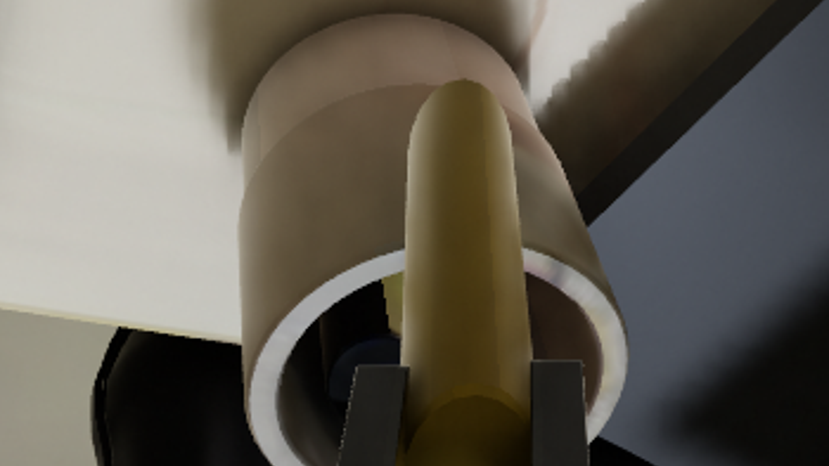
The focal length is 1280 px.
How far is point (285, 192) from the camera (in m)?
0.307
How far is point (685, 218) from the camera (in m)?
0.368
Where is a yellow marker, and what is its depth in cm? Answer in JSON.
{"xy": [467, 452], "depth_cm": 15.5}
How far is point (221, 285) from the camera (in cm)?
41.0
